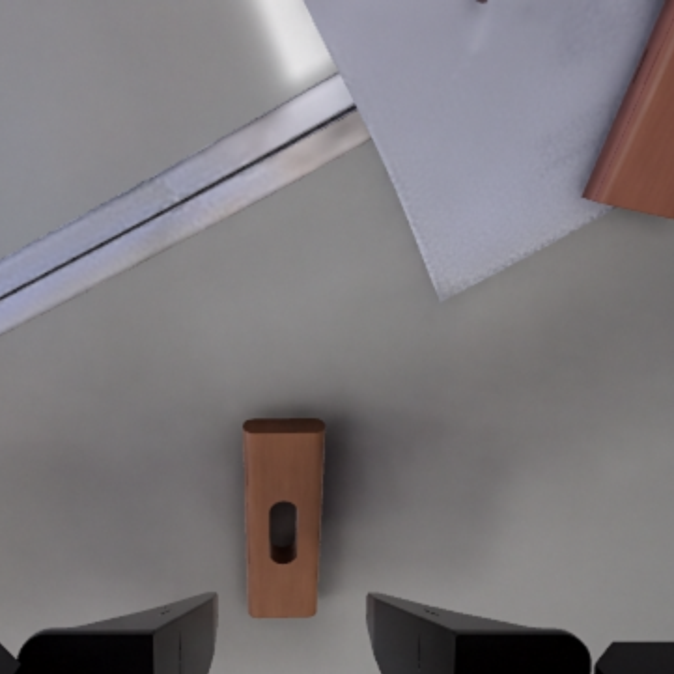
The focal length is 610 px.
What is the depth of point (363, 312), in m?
0.20
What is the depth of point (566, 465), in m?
0.23
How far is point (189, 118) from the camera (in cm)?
17.1
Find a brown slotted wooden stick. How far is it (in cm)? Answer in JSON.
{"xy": [280, 471], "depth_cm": 21.4}
